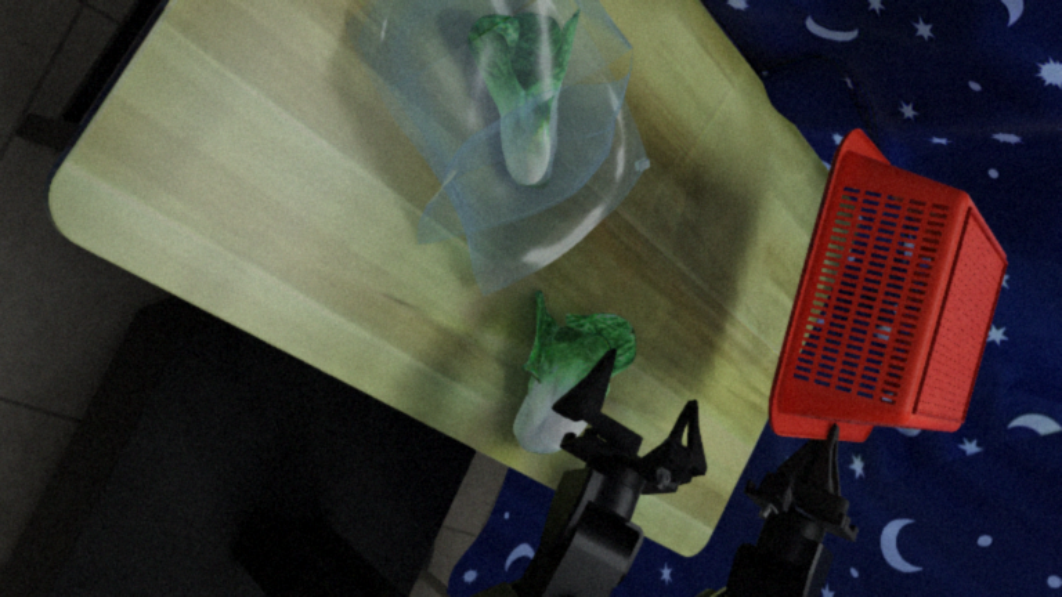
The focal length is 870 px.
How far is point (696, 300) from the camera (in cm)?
116.1
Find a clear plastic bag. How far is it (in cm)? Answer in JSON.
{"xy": [520, 84], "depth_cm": 79.4}
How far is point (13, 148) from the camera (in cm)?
128.2
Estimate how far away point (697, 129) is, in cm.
109.4
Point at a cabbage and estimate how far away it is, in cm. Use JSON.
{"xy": [534, 159], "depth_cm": 87.2}
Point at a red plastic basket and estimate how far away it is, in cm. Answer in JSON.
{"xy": [958, 271], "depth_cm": 73.8}
